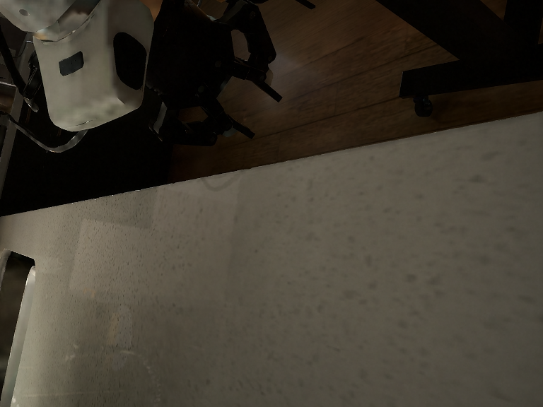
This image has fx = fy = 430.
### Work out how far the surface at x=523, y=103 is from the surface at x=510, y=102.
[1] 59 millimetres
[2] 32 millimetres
[2] 32 millimetres

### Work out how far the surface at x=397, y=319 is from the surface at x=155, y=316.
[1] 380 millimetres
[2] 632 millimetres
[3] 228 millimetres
[3] 228 millimetres

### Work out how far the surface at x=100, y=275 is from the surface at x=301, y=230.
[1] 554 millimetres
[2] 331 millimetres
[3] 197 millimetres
[2] 331 millimetres

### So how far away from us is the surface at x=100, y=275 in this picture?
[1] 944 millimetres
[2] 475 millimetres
[2] 475 millimetres

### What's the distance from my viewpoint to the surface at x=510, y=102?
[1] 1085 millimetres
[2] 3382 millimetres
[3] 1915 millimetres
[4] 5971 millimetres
[1] 1085 millimetres

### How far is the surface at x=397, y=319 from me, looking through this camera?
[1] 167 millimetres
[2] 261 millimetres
[1] 167 millimetres

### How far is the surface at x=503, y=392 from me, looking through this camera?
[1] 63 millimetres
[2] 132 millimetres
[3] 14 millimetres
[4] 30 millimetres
[2] 132 millimetres

